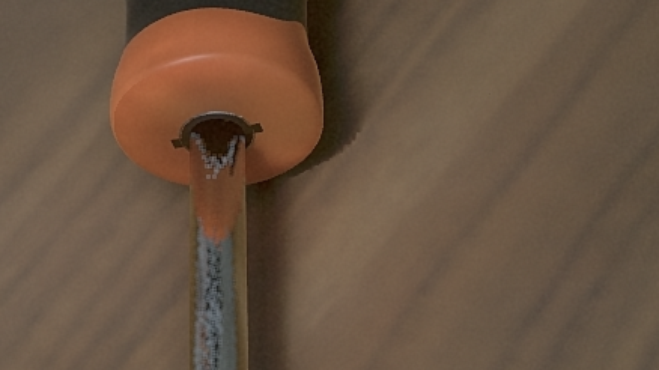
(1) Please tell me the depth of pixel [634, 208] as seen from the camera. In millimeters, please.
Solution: 418 mm
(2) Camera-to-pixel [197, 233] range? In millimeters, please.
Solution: 412 mm
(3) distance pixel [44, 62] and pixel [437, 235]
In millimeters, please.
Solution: 82 mm
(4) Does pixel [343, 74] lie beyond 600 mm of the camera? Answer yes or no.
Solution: No
